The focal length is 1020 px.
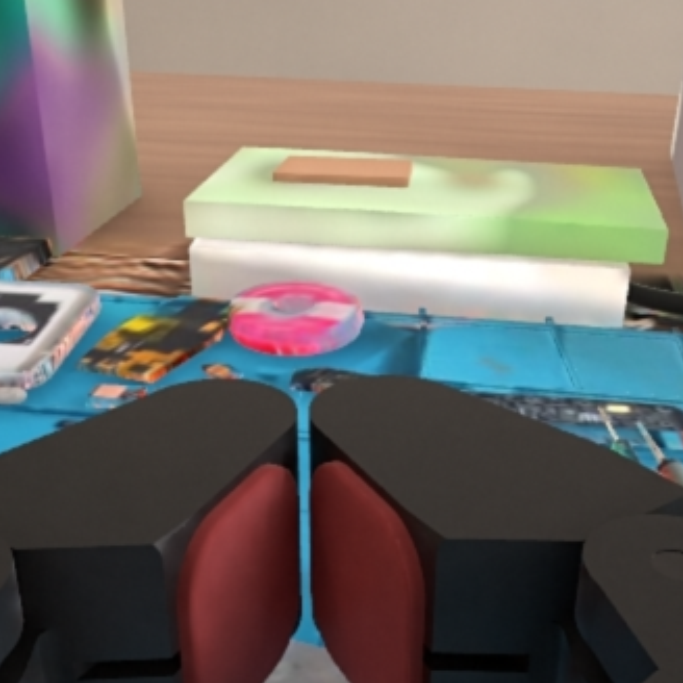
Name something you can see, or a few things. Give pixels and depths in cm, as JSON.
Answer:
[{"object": "pale green box", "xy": [540, 200], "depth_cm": 38.4}, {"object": "pink spool", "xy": [271, 319], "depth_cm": 34.4}]

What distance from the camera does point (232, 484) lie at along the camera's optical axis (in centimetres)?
13.5

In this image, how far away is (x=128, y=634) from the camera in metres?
0.13

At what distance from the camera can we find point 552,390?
0.32 meters

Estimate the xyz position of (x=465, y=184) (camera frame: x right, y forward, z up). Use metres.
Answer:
(0.048, 0.402, 0.061)

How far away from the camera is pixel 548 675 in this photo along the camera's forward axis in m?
0.13

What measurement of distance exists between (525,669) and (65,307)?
10.31 inches

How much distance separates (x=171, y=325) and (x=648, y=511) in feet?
0.82

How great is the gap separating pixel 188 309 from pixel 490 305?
11.0cm

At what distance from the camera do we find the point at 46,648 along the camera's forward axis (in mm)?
125

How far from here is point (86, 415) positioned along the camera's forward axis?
30.5 cm

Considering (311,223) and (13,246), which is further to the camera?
(13,246)

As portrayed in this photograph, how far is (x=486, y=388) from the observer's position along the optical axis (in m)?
0.32

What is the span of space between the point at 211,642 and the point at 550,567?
0.04 meters

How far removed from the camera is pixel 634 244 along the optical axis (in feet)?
1.19

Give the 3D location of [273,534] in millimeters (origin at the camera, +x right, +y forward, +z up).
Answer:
(-10, 144, -28)
